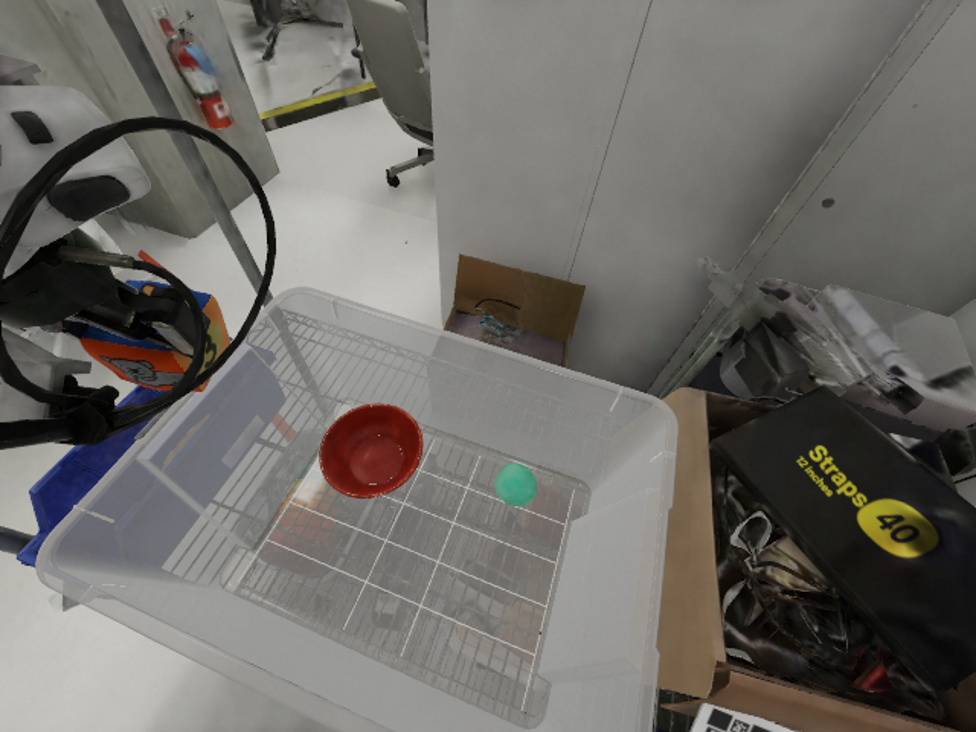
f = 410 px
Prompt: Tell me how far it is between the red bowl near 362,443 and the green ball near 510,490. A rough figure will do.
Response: 0.27 m

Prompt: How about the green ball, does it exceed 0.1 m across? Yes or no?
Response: no

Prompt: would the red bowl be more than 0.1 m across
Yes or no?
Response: yes

